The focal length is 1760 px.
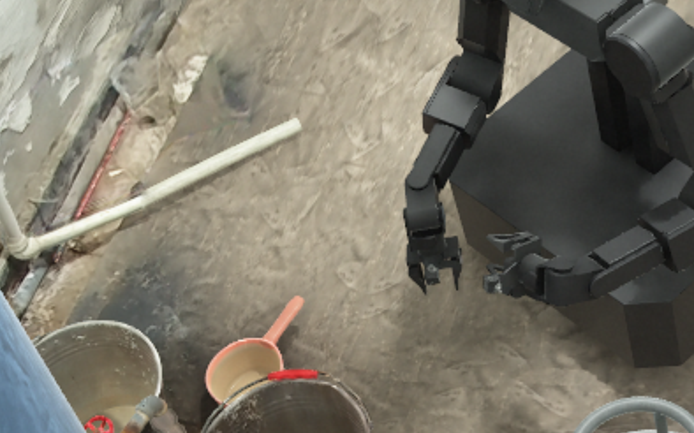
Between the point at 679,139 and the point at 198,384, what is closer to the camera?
the point at 679,139

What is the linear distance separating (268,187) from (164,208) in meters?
0.245

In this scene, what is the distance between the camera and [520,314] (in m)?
3.604

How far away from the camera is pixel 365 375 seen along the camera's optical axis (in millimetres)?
3595

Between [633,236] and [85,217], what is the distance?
1.358 meters

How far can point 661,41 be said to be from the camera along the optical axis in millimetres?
2900

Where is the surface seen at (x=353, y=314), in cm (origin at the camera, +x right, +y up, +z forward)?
(1.3, -20.5, 370.2)

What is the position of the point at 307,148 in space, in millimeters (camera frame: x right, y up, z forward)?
(-91, 155, 4036)

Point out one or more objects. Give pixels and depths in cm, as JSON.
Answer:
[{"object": "off-white pipe", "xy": [27, 245], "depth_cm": 388.2}, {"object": "tap pipe", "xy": [148, 407], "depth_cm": 291.2}]

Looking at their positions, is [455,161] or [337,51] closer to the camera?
[455,161]

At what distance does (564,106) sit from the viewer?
3.595 meters

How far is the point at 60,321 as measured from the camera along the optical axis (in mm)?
3881

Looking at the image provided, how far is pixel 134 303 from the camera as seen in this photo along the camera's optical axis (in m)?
3.864

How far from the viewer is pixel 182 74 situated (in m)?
4.283

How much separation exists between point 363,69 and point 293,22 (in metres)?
0.267

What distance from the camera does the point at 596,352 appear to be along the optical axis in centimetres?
350.2

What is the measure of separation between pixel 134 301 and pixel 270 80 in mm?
677

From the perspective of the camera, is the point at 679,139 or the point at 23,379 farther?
the point at 679,139
